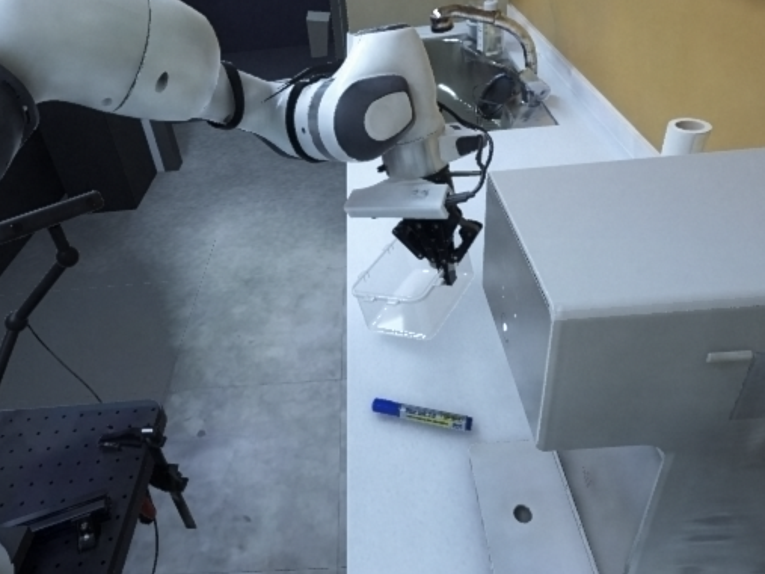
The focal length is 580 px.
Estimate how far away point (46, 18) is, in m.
0.407
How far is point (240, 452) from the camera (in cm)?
172.3
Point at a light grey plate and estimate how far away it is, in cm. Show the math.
Position in the image: (509, 475)
Edges: (485, 533), (573, 515)
Span in the image = sqrt((573 - 485)**2 + (533 - 515)**2) = 90 px
Actual span ~ 9.2 cm
Depth = focal length * actual span / span in the image = 580 * 9.2 / 90 = 59.3 cm
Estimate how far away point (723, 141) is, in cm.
93.7
